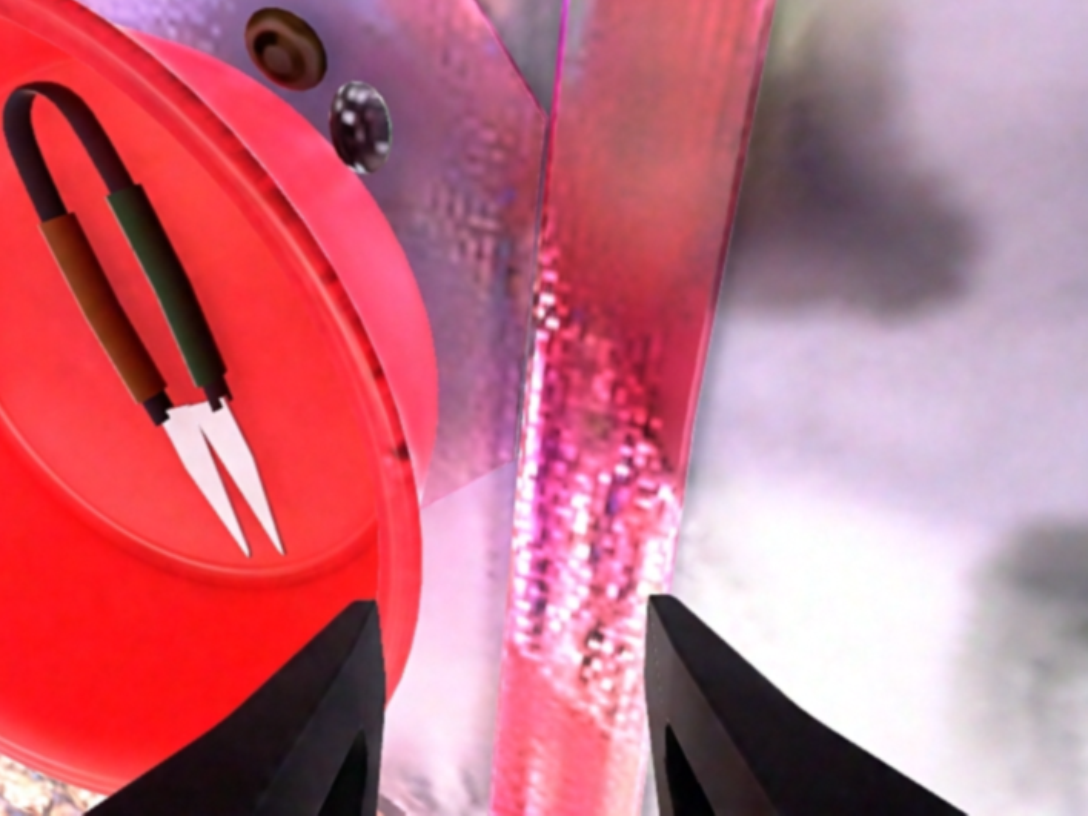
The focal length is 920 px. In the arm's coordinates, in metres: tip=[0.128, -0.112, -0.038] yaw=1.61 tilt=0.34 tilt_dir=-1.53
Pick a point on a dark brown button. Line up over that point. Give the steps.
Dark brown button: at (292, 46)
Spot straight below the gripper: (623, 416)
Error right in the image: about -0.056 m
Error up in the image: about 0.062 m
Image right, in the arm's axes = (cos(yaw), sin(yaw)) = (cos(1.61), sin(1.61)) = (-0.039, 0.999)
Image up, in the arm's axes = (-sin(yaw), cos(yaw)) = (-0.999, -0.039)
Move = error right * image right + error up * image up = -0.056 * (-0.039, 0.999) + 0.062 * (-0.999, -0.039) = (-0.060, -0.058) m
Goal = tip + move = (0.128, -0.112) + (-0.060, -0.058) = (0.068, -0.170) m
Length of the move = sqrt((-0.060)^2 + (-0.058)^2) = 0.083 m
Lined up already (within 0.02 m)? 0.083 >= 0.02, so no
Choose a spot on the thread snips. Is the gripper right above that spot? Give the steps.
Thread snips: at (200, 358)
Spot straight below the gripper: (623, 416)
Error right in the image: about -0.083 m
Error up in the image: about 0.004 m
Image right, in the arm's axes = (cos(yaw), sin(yaw)) = (cos(1.61), sin(1.61)) = (-0.039, 0.999)
Image up, in the arm's axes = (-sin(yaw), cos(yaw)) = (-0.999, -0.039)
Move = error right * image right + error up * image up = -0.083 * (-0.039, 0.999) + 0.004 * (-0.999, -0.039) = (-0.001, -0.083) m
Goal = tip + move = (0.128, -0.112) + (-0.001, -0.083) = (0.127, -0.195) m
Length of the move = sqrt((-0.001)^2 + (-0.083)^2) = 0.083 m
Lined up (within 0.02 m)? 0.083 >= 0.02, so no
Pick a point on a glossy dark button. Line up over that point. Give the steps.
Glossy dark button: at (357, 106)
Spot straight below the gripper: (623, 416)
Error right in the image: about -0.044 m
Error up in the image: about 0.053 m
Image right, in the arm's axes = (cos(yaw), sin(yaw)) = (cos(1.61), sin(1.61)) = (-0.039, 0.999)
Image up, in the arm's axes = (-sin(yaw), cos(yaw)) = (-0.999, -0.039)
Move = error right * image right + error up * image up = -0.044 * (-0.039, 0.999) + 0.053 * (-0.999, -0.039) = (-0.051, -0.046) m
Goal = tip + move = (0.128, -0.112) + (-0.051, -0.046) = (0.077, -0.158) m
Length of the move = sqrt((-0.051)^2 + (-0.046)^2) = 0.069 m
Lined up already (within 0.02 m)? 0.069 >= 0.02, so no
